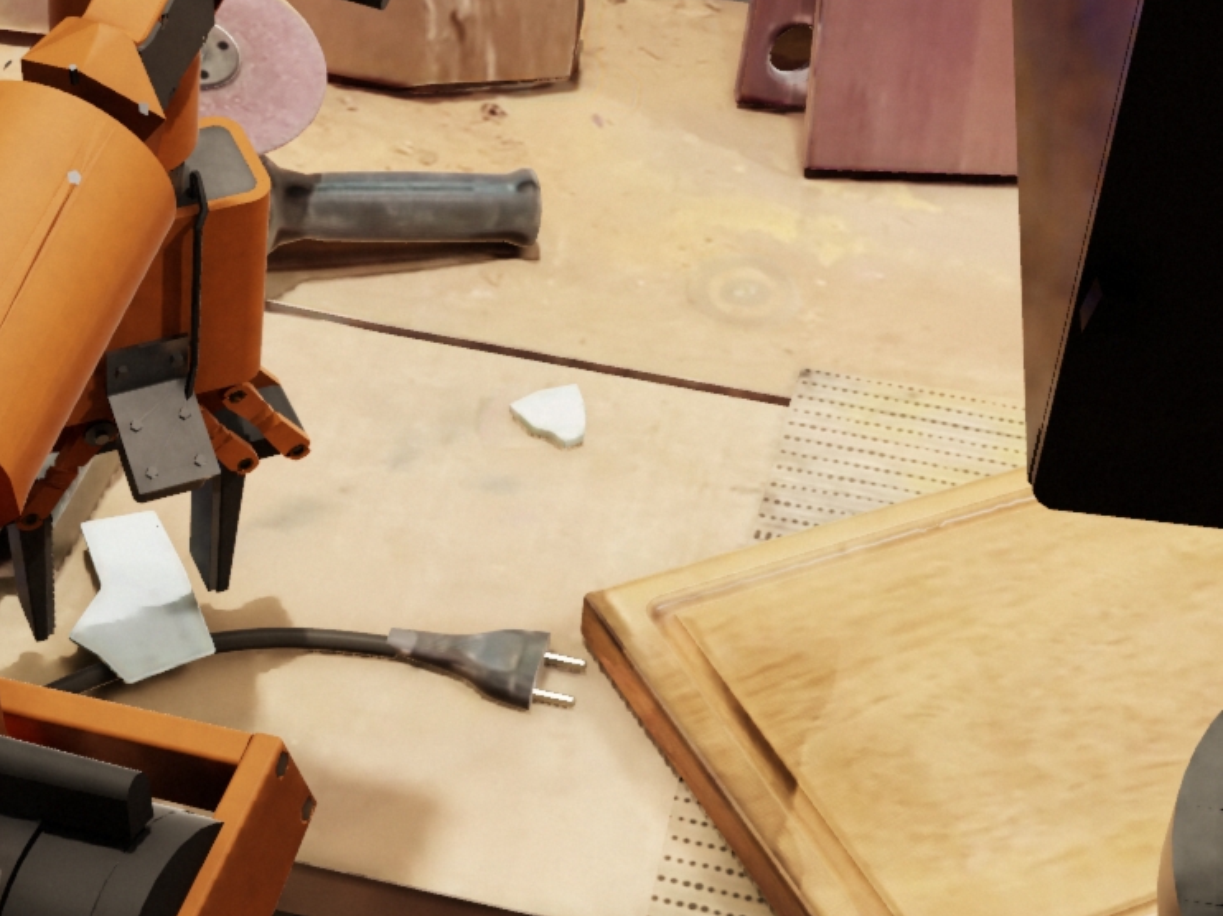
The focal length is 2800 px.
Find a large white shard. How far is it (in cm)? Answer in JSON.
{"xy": [139, 631], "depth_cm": 99.5}
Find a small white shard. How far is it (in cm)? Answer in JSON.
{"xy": [561, 415], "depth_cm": 110.0}
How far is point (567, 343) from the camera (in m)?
1.143
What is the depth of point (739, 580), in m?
1.010
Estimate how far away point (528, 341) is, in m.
1.144
